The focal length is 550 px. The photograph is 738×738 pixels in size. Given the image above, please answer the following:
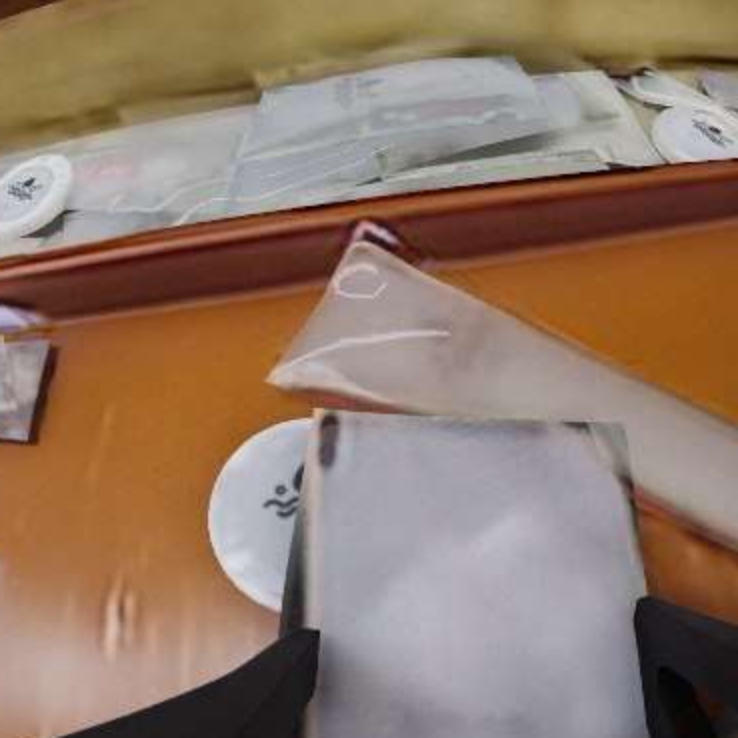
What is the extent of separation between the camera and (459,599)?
3.47 inches

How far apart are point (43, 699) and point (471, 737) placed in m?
0.090

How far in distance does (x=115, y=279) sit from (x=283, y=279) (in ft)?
0.154

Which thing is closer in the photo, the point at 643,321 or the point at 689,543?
the point at 689,543

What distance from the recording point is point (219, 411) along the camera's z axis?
0.430 ft

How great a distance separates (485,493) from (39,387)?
4.58 inches

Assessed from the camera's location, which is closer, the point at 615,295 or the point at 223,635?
the point at 223,635

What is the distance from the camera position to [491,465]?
0.339 feet

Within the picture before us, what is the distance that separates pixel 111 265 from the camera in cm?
13.4

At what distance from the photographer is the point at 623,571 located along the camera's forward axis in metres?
0.097

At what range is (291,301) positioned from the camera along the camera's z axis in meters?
0.147

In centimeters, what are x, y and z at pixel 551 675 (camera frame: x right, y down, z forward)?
(2.9, 5.4, 8.1)

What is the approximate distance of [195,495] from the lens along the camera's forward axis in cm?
12.0

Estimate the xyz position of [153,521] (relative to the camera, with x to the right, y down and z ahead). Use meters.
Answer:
(-0.049, 0.036, 0.117)

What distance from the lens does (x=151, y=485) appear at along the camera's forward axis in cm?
12.2

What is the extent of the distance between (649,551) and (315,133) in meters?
0.152

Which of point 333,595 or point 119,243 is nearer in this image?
point 333,595

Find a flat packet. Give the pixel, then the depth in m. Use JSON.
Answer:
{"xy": [423, 81], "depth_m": 0.178}
